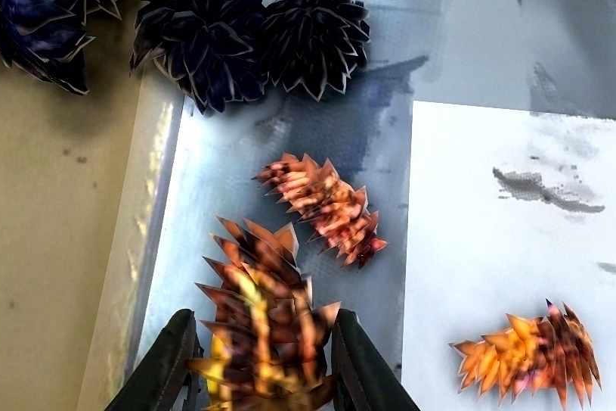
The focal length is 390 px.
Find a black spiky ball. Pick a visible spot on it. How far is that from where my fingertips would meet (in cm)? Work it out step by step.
Where the fingertips would meet: at (264, 325), depth ≈ 10.1 cm
Black spiky ball: at (184, 38), depth ≈ 18.0 cm
Forward = object depth − fingertip depth = 18.0 − 10.1 = 7.9 cm
Right of the fingertips ≈ -3.7 cm
Down from the fingertips ≈ -10.5 cm
Total distance = √(forward² + right² + down²) = √(7.9² + (-3.7)² + (-10.5)²) = 13.7 cm
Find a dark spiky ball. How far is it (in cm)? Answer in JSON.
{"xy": [51, 17], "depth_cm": 16.3}
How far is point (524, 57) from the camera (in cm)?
21.6
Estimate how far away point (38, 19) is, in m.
0.162
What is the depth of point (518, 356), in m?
0.167
